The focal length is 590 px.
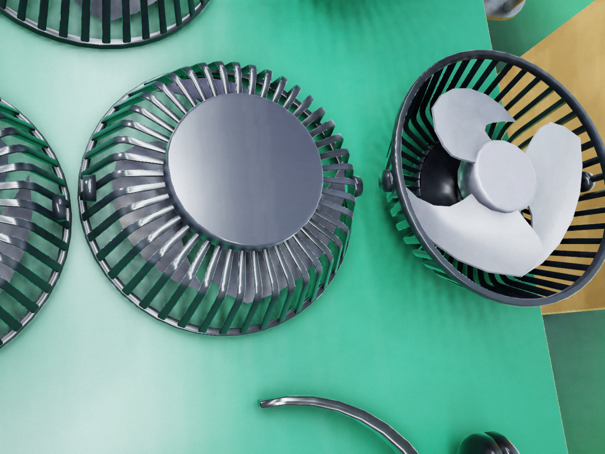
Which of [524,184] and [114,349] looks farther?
[524,184]

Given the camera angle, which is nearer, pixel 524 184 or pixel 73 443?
pixel 73 443

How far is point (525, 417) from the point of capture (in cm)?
35.1

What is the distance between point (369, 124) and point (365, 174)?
33 millimetres

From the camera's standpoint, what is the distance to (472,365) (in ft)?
1.14

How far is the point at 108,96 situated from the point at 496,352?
26.3cm

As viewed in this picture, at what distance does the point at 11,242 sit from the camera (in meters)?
0.24

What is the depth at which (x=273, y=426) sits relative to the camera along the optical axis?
0.981 ft

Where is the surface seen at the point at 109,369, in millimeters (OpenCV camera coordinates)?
(-90, 67, 279)

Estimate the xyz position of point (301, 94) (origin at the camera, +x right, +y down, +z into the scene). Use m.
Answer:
(0.000, -0.078, 0.349)

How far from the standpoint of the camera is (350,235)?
0.33 metres

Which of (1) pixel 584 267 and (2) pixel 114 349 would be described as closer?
(2) pixel 114 349

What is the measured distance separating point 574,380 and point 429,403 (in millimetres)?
1110

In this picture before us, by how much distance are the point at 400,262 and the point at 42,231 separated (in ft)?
0.63

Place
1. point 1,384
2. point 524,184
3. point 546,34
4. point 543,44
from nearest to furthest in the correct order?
point 1,384 → point 524,184 → point 543,44 → point 546,34

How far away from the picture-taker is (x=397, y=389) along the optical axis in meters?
0.33

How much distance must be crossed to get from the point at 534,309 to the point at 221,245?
0.21 metres

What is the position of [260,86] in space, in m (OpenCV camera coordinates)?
(-0.024, -0.080, 0.338)

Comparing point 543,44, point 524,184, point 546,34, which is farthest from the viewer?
point 546,34

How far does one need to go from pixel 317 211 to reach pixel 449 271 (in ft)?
0.24

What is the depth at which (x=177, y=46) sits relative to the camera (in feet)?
1.08

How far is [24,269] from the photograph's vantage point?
246 millimetres

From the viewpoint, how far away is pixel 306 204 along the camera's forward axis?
0.910 feet
